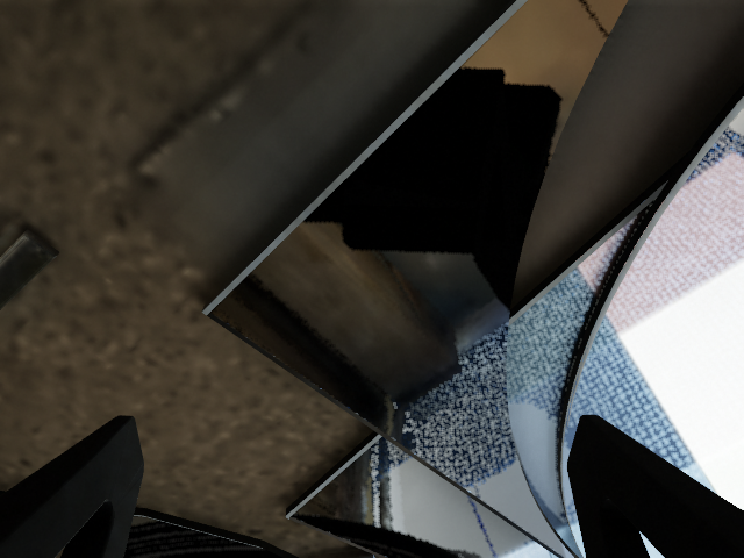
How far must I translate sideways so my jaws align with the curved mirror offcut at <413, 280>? Close to 12 mm right.
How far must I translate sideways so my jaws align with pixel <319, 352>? Close to 9 mm left.
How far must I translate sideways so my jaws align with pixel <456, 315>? Close to 22 mm right.
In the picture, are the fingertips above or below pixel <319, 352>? In the picture, the fingertips are below pixel <319, 352>.
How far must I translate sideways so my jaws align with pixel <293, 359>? Close to 14 mm left.
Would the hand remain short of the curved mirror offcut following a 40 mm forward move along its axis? Nope.
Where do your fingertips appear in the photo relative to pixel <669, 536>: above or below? The fingertips appear above pixel <669, 536> in the photo.
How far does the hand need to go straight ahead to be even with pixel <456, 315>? 25 mm along the approach axis.
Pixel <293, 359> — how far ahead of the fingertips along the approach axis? Estimated 26 mm.
